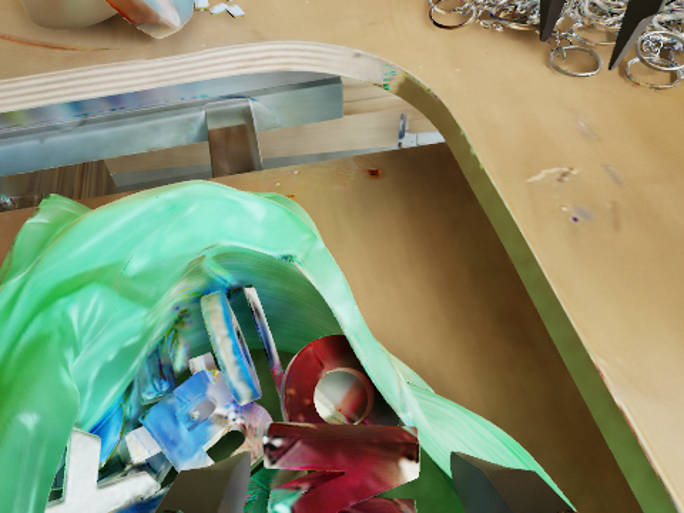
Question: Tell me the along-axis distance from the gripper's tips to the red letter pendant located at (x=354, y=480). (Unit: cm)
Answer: 1.0

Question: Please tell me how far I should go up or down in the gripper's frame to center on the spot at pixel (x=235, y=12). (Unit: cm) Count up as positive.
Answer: 19.7

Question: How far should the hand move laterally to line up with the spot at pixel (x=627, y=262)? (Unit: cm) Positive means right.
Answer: 10.0

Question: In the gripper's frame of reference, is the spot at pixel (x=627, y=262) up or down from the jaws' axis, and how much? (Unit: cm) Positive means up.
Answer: 5.7

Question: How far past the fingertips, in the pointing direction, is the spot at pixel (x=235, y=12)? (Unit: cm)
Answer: 15.1

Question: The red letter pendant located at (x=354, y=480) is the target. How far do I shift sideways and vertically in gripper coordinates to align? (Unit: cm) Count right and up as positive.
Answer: 0.2, -1.0

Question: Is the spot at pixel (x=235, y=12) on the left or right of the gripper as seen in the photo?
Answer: left

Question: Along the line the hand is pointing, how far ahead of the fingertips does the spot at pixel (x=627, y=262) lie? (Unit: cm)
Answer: 3.4

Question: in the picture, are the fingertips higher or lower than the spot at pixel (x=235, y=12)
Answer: lower

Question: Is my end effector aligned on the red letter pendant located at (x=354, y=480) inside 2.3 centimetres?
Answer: yes

